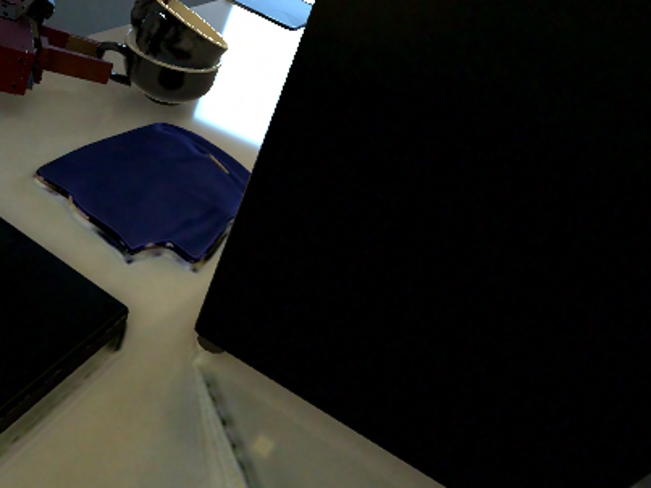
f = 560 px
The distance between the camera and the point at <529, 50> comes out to 223 millimetres.
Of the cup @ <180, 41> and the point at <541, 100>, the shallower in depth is the point at <541, 100>.
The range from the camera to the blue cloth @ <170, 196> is 465 millimetres.
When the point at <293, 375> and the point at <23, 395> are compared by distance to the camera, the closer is the point at <23, 395>.
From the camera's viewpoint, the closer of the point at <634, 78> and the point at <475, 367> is the point at <634, 78>.
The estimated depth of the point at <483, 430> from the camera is 322 millimetres.
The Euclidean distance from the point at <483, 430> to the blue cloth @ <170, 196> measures 296 millimetres.
